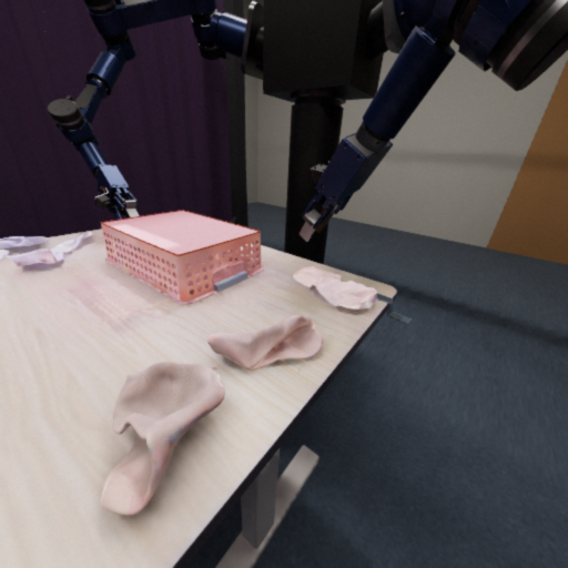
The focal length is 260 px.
Q: Tell me the distance between the camera and the pale pink sock at x=336, y=292.
A: 45.3 cm.
Q: Tell me the distance between the camera and the pink basket at x=183, y=236.
A: 47.4 cm.
Q: Tell me the distance between the camera and the light pink sock at x=297, y=334.
A: 35.5 cm.
Q: Tell me the distance between the camera and the point at x=362, y=79.
A: 67.2 cm.
Q: Tell me the distance between the camera and the point at x=547, y=26.
A: 18.3 cm.
Q: Tell me the distance between the camera and the point at x=250, y=59.
A: 79.4 cm.
